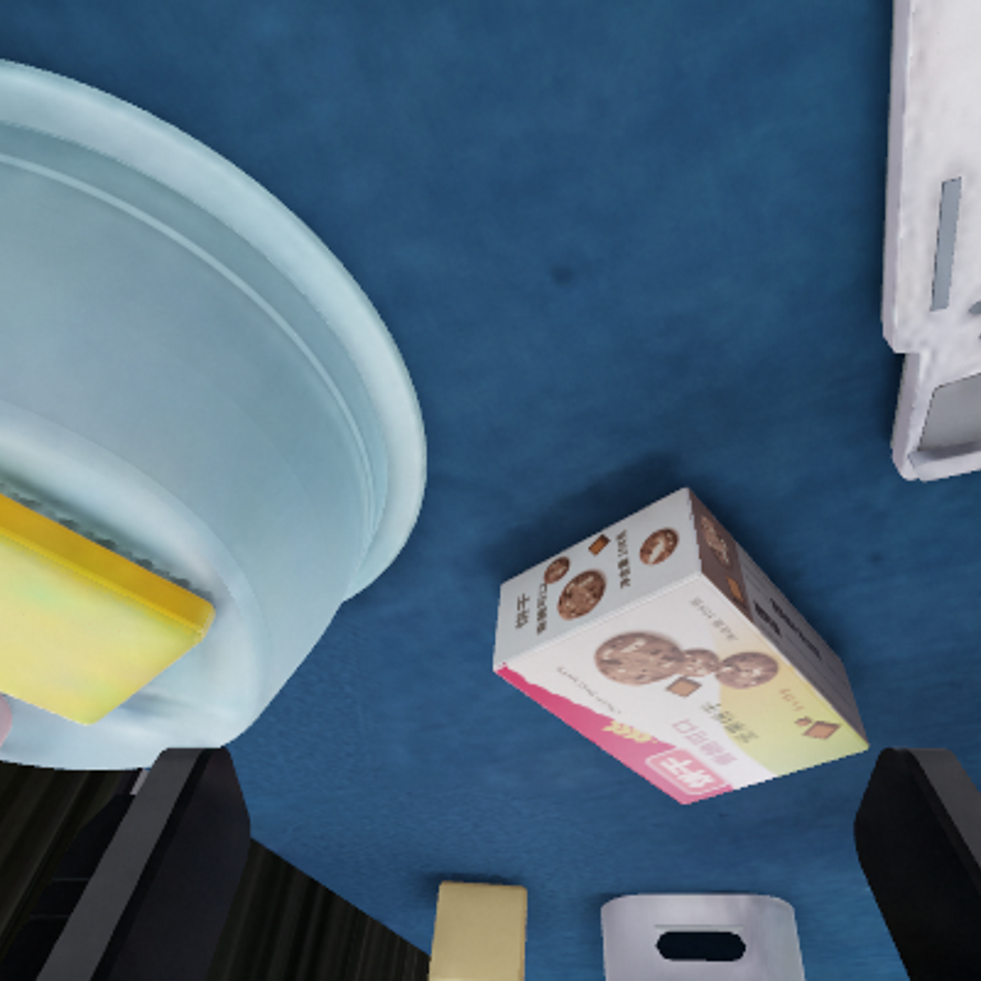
Of the spot at x=935, y=420 and the yellow sponge block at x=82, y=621, the one with less distance to the fingertips is the yellow sponge block.
Relative to the end effector, the spot at x=244, y=643 falls on the left.
The camera sees the spot at x=244, y=643 at a depth of 20.6cm.
